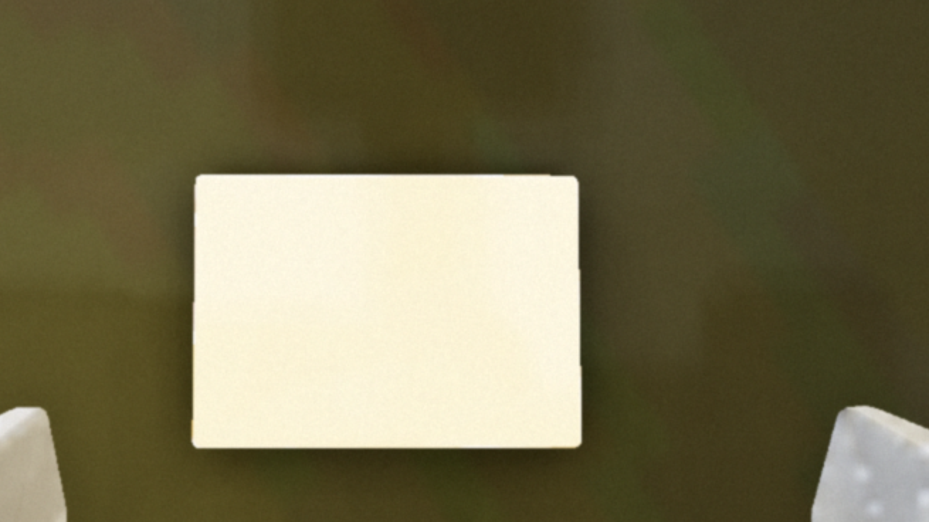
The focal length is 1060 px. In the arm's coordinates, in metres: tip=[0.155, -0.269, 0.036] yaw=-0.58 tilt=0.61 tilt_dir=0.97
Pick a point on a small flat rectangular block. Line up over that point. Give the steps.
Small flat rectangular block: at (413, 348)
Where the gripper would land: (424, 446)
Error right in the image ≈ -0.002 m
Error up in the image ≈ 0.012 m
Image right, in the arm's axes = (cos(yaw), sin(yaw)) = (cos(-0.58), sin(-0.58)) = (0.836, -0.548)
Image up, in the arm's axes = (-sin(yaw), cos(yaw)) = (0.548, 0.836)
Move = error right · image right + error up · image up = -0.002 · (0.836, -0.548) + 0.012 · (0.548, 0.836) = (0.005, 0.011) m
Target = tip + move = (0.155, -0.269) + (0.005, 0.011) = (0.160, -0.258) m
Length of the move = √(0.005² + 0.011²) = 0.012 m
Lined up before moving (within 0.02 m)? 0.012 < 0.02, so yes
